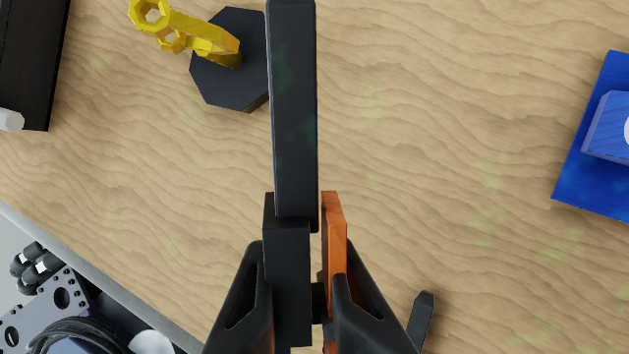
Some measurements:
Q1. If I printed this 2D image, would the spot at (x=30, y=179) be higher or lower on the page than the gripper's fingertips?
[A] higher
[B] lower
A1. A

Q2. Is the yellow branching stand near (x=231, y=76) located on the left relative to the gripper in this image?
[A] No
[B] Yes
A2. B

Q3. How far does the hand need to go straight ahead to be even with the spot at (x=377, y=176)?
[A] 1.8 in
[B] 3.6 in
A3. B

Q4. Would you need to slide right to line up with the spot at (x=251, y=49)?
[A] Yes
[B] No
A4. B

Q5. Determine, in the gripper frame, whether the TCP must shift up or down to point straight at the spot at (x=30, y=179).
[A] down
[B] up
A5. A

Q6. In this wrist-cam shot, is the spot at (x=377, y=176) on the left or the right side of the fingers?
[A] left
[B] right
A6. B

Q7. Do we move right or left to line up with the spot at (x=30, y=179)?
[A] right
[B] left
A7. B

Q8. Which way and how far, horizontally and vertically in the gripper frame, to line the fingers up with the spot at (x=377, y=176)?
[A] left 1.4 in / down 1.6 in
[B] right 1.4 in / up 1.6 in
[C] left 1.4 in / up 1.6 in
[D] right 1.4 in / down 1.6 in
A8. D

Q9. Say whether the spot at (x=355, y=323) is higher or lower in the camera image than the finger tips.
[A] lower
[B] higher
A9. A

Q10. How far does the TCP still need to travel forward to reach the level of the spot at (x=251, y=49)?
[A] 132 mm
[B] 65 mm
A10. A

